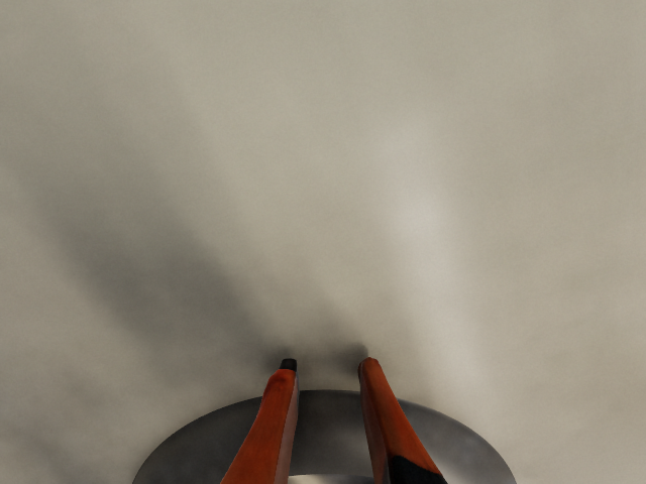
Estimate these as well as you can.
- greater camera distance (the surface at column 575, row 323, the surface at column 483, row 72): surface at column 575, row 323
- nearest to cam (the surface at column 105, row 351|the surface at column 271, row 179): surface at column 271, row 179
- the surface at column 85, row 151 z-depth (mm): 78
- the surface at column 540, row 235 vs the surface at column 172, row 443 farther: surface at column 172, row 443
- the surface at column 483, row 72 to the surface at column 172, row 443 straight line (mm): 215
